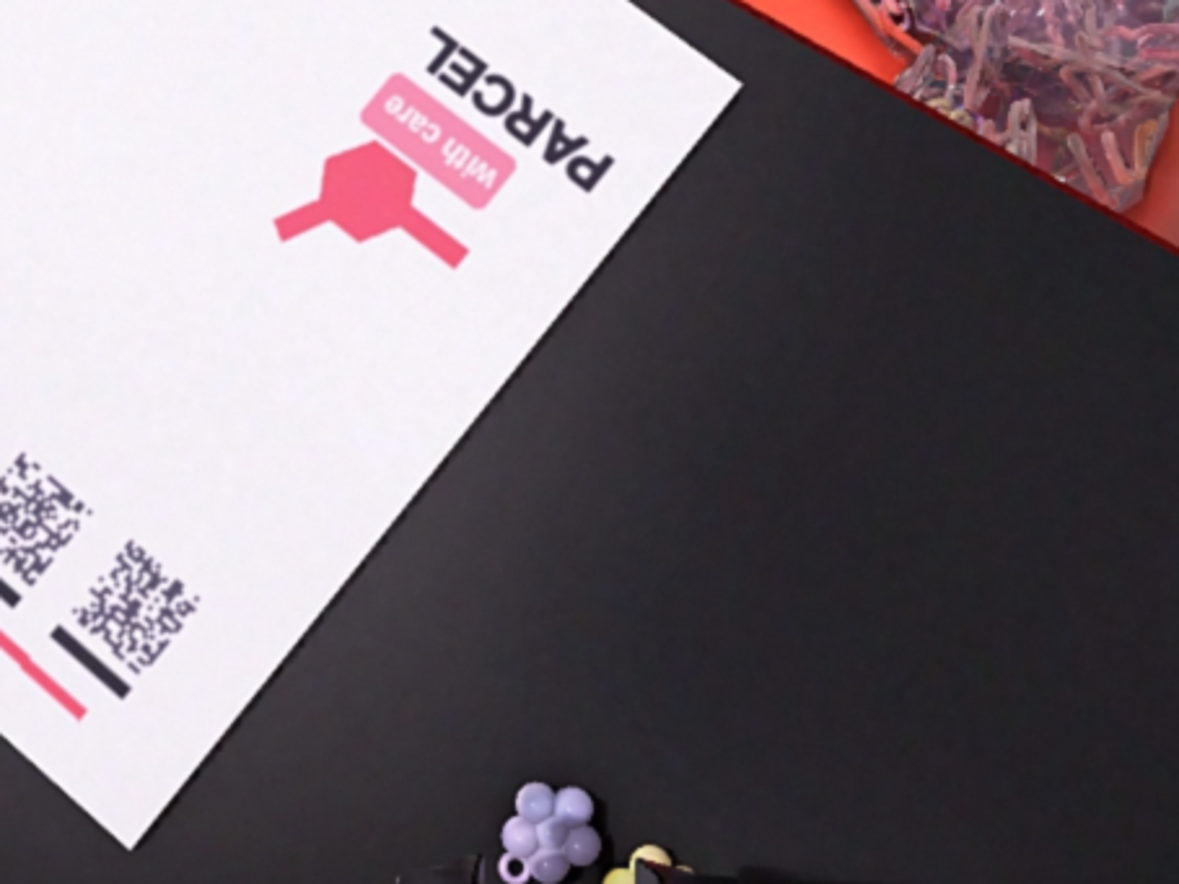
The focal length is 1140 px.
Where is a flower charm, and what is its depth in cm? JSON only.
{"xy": [560, 820], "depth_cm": 26.2}
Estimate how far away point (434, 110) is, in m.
0.288
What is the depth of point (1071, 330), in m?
0.274
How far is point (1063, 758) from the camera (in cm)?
26.4
